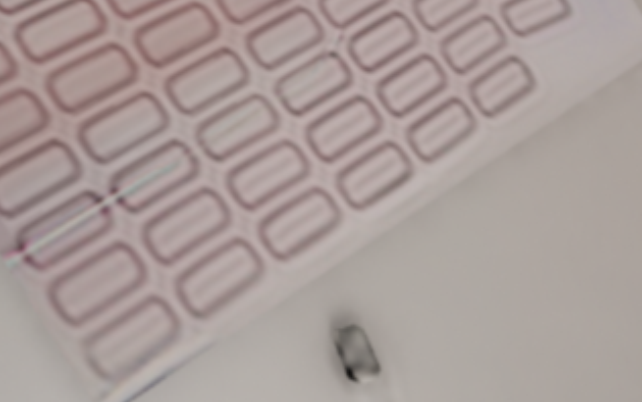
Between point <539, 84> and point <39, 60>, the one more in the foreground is point <39, 60>.
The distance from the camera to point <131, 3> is 8.2 inches.
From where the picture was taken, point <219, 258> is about 8.0 inches away.
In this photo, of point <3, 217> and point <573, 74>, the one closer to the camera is point <3, 217>.
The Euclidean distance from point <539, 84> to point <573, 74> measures 0.5 inches.
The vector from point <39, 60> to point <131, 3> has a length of 1.1 inches.
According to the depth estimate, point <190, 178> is 8.0 inches from the camera.
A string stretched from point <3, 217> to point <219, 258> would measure 2.0 inches.
